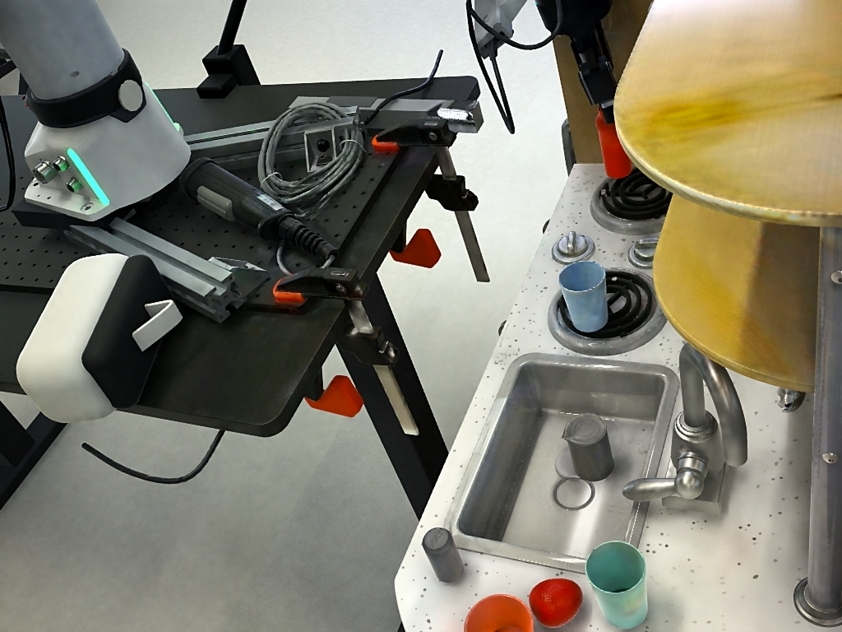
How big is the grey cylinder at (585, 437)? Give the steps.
Physical span ≈ 7.4 cm
Edges: (577, 414), (602, 479)
Span in pixels = √((602 − 577)² + (479 − 414)²) = 70 px
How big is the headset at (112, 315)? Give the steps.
Physical span ≈ 18.9 cm
Edges: (56, 421), (144, 255)
Span in pixels = √((144 − 56)² + (421 − 255)²) = 188 px
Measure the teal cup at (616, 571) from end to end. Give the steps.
Physical span ≈ 7.6 cm
Edges: (604, 542), (639, 624)
Span in pixels = √((639 − 604)² + (624 − 542)²) = 89 px
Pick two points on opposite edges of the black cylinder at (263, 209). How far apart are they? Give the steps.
Physical span ≈ 4.0 cm
Edges: (252, 228), (271, 198)
Span in pixels = √((271 − 252)² + (228 − 198)²) = 36 px
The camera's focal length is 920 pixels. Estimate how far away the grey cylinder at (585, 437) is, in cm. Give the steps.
Distance from the camera = focal length × physical span / span in pixels = 920 × 7.4 / 70 = 97.3 cm
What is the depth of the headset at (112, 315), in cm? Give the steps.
Distance from the camera = focal length × physical span / span in pixels = 920 × 18.9 / 188 = 92.5 cm
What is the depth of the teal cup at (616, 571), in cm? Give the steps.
Distance from the camera = focal length × physical span / span in pixels = 920 × 7.6 / 89 = 78.6 cm
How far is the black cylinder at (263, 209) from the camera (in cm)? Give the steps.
Distance from the camera = focal length × physical span / span in pixels = 920 × 4.0 / 36 = 102.2 cm
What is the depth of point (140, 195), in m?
1.083
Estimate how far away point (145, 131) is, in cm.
106.8
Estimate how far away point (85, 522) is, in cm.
180.7
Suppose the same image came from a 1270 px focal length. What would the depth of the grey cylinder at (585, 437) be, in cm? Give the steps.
Distance from the camera = focal length × physical span / span in pixels = 1270 × 7.4 / 70 = 134.3 cm
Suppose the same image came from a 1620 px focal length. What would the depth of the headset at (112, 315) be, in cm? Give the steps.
Distance from the camera = focal length × physical span / span in pixels = 1620 × 18.9 / 188 = 162.9 cm
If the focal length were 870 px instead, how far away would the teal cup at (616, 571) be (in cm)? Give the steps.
Distance from the camera = focal length × physical span / span in pixels = 870 × 7.6 / 89 = 74.3 cm
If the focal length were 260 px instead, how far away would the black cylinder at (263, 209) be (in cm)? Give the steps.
Distance from the camera = focal length × physical span / span in pixels = 260 × 4.0 / 36 = 28.9 cm
